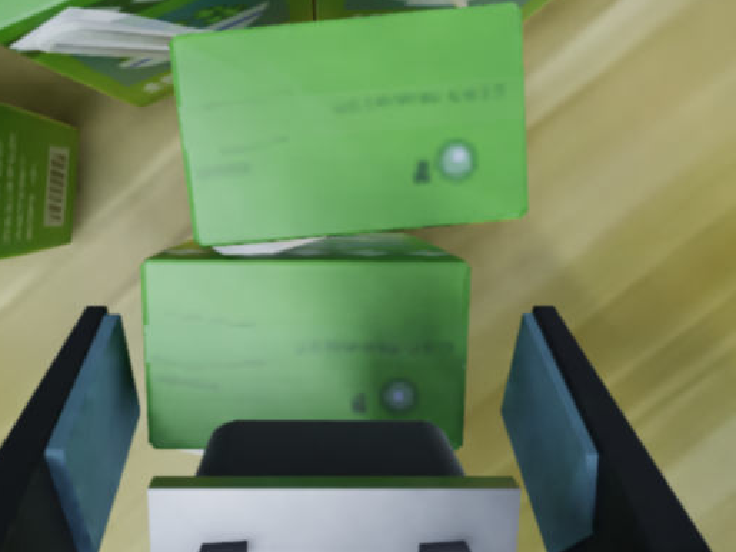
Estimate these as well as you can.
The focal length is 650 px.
- farther object (the spot at <33, 173> | the spot at <423, 165>): The spot at <33, 173>.
- z offset the spot at <146, 362> from the spot at <399, 501>: 0.08 m.
- the spot at <422, 45> distance from viewpoint: 0.12 m.
